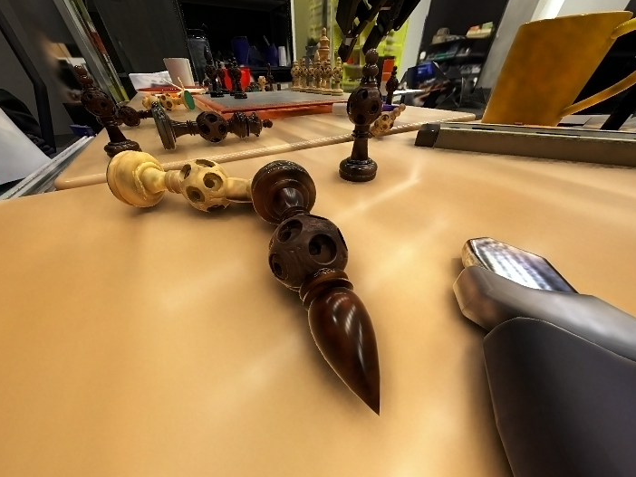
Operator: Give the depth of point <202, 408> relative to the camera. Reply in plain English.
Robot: Roughly 5 cm.
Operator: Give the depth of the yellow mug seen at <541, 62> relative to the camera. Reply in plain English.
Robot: Roughly 23 cm.
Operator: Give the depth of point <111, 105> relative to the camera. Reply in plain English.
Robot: Roughly 19 cm.
